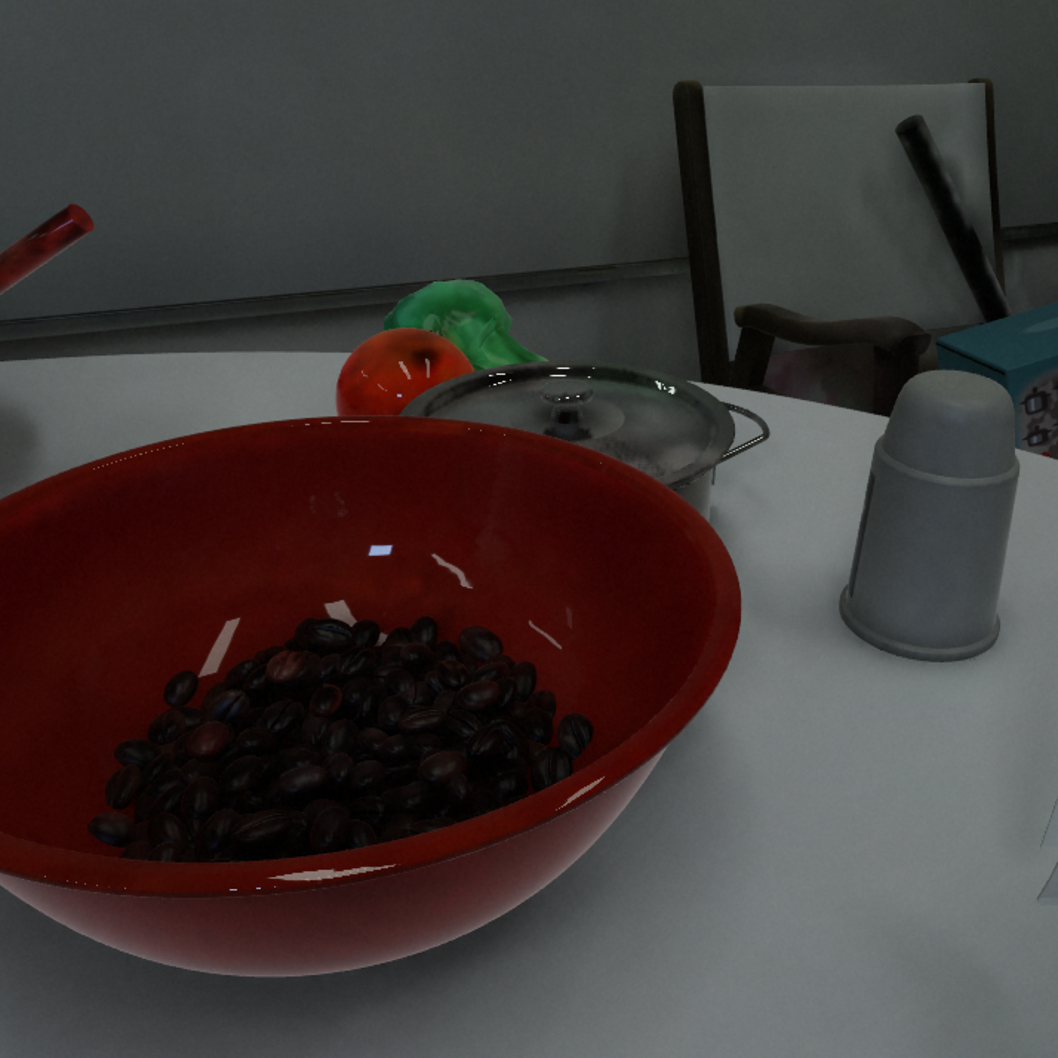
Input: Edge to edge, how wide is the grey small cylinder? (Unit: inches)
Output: 1.5
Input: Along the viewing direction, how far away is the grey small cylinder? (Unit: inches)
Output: 11.4
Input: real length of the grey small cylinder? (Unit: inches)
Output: 3.1
